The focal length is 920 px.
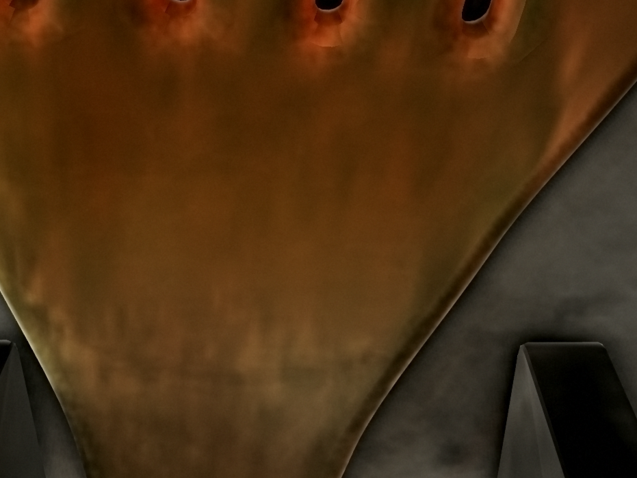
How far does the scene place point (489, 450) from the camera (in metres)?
0.09

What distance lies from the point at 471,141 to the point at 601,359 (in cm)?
2.4

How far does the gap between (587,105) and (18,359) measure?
0.05 m

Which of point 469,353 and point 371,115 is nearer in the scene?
point 371,115

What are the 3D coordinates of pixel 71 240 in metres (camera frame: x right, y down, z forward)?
(-0.017, 0.000, 0.064)

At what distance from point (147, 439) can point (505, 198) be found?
3.5 centimetres

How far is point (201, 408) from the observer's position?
73mm

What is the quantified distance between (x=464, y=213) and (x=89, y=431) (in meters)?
0.04

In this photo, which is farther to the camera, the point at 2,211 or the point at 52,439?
the point at 52,439

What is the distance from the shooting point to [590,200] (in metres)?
0.07

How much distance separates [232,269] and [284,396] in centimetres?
1.3

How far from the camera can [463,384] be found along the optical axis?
0.275 ft

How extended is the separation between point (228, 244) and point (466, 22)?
0.072 ft

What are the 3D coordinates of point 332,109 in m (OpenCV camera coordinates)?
(0.001, -0.008, 0.060)

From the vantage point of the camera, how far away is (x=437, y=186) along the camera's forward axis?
0.06 metres

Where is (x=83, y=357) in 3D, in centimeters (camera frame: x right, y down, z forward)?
(-1.8, 0.9, 6.9)

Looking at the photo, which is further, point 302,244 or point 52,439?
point 52,439

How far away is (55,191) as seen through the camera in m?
0.06

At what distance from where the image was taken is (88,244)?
0.06 metres

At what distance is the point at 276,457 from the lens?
77 millimetres

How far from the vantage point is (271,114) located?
6.0cm
